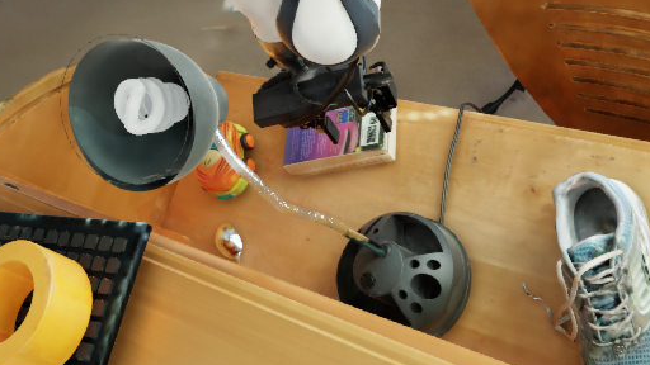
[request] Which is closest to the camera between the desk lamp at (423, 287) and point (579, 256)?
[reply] Point (579, 256).
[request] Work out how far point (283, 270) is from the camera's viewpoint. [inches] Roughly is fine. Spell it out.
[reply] Forty-five inches.
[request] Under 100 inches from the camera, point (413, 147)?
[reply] Yes.
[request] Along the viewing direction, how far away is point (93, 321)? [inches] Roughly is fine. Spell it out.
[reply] Twenty-seven inches.
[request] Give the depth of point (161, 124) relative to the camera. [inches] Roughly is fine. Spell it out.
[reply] Twenty-seven inches.
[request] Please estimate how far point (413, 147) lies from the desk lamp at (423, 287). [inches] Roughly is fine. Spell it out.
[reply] Nine inches.
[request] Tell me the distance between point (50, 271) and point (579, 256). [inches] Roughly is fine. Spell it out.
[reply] Twenty inches.
